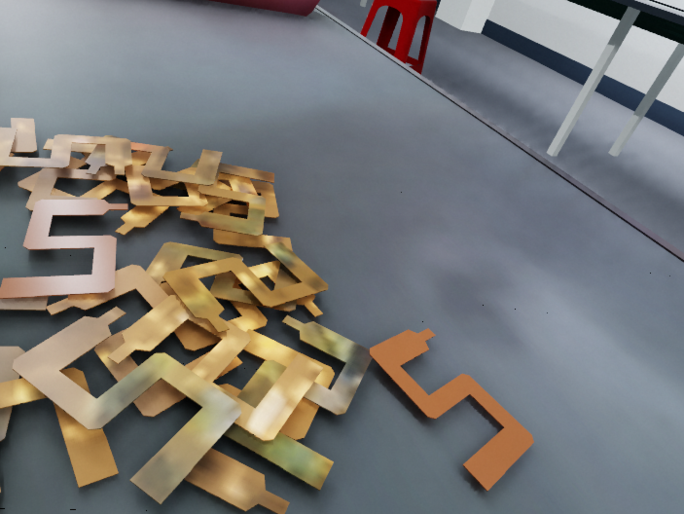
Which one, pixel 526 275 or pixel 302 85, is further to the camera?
pixel 302 85

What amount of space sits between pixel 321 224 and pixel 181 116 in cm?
6.2

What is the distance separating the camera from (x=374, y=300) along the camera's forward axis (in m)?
0.103

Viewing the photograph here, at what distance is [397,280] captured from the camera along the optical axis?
0.111 meters

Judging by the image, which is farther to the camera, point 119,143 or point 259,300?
point 119,143

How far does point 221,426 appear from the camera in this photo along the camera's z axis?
64 millimetres

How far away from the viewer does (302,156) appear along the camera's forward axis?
149mm

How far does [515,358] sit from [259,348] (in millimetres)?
52

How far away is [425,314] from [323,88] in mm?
131

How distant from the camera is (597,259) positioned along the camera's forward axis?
146 millimetres

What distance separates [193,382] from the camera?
0.225 ft

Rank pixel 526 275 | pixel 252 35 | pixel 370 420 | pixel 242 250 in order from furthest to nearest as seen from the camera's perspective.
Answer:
pixel 252 35
pixel 526 275
pixel 242 250
pixel 370 420

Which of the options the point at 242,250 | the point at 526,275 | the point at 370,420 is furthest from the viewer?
the point at 526,275

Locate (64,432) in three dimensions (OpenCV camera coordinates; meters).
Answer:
(-0.035, 0.022, 0.061)

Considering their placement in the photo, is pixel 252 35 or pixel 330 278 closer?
pixel 330 278

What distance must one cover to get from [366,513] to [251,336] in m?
0.033

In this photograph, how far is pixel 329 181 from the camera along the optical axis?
0.460 ft

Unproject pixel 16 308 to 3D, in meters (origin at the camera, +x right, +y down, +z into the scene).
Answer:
(-0.050, 0.008, 0.074)

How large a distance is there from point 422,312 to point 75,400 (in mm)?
67

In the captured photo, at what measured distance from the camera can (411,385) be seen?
83 mm

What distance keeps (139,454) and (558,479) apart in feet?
0.209

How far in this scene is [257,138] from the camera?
150mm

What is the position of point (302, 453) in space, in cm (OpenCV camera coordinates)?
(-0.6, 2.7, 6.7)
